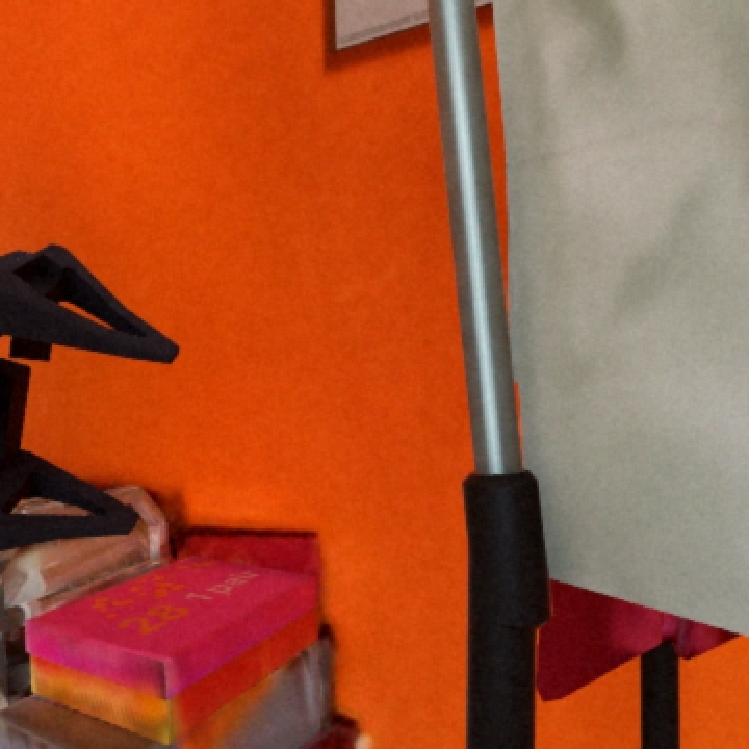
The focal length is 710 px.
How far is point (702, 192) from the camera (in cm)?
18.4
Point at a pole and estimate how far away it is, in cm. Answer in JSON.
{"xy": [508, 585], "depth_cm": 23.1}
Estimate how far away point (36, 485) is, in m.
0.36
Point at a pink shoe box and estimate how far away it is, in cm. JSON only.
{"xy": [211, 654], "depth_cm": 58.5}
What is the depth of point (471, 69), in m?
0.24
